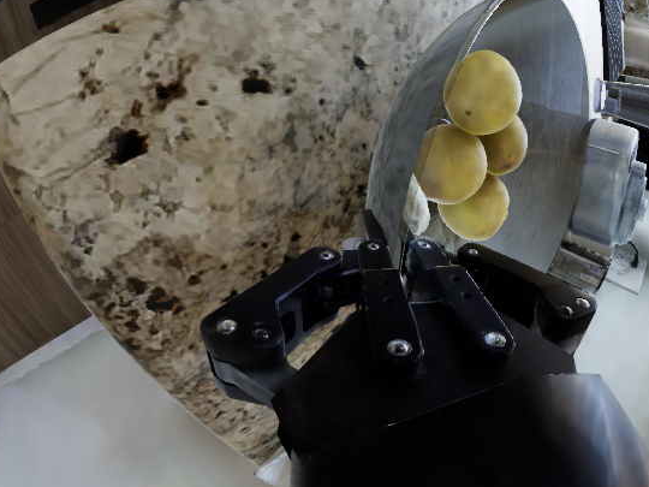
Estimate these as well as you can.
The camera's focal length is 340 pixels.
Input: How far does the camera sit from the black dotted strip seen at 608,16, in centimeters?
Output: 49.4
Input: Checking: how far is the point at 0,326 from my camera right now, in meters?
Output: 0.790
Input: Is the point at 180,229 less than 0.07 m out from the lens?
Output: No
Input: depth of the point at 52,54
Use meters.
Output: 0.105
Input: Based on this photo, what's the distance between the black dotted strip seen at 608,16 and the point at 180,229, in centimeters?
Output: 101.6
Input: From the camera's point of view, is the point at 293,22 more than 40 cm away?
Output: No
